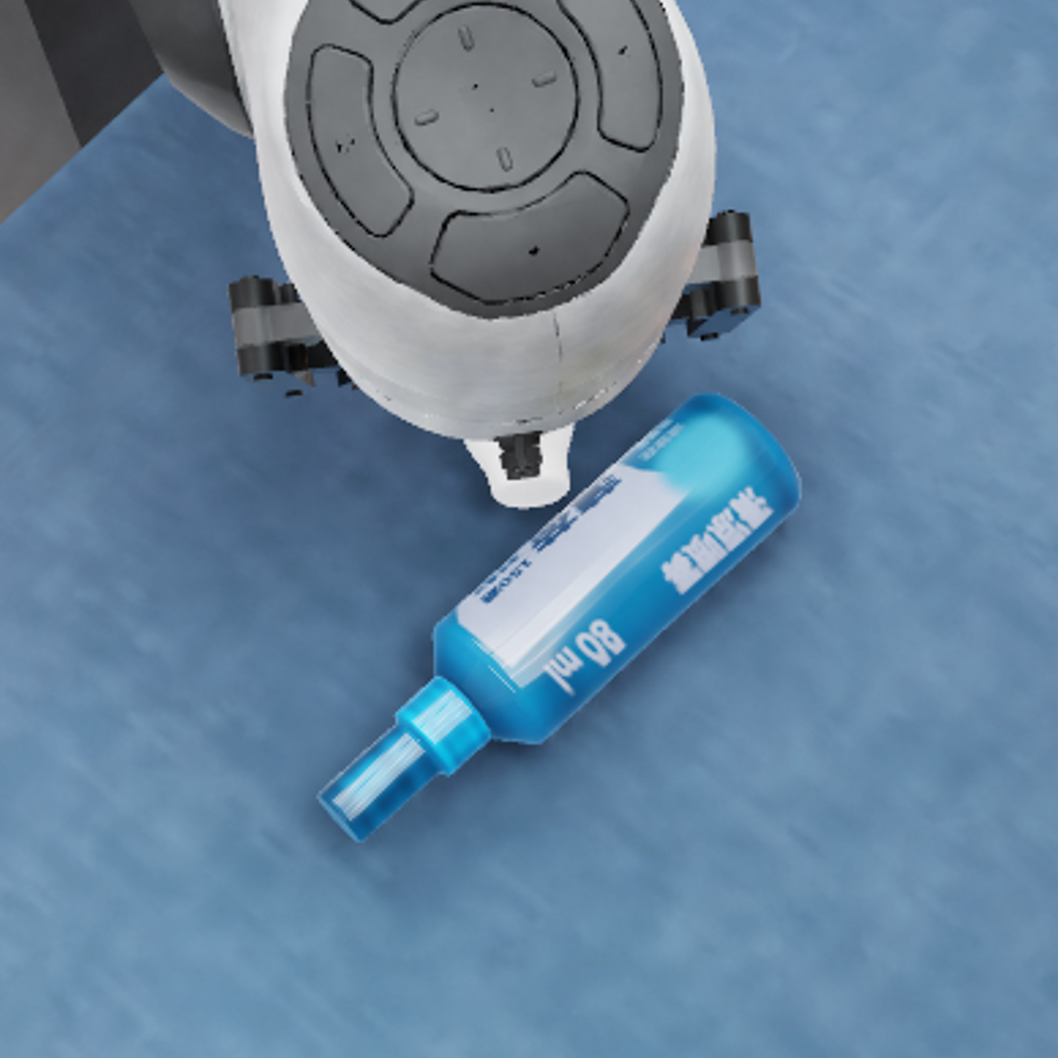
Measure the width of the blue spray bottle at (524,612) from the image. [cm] 4.4 cm
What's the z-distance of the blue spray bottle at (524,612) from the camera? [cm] 75.6 cm
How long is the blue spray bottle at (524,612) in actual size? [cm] 11.2 cm
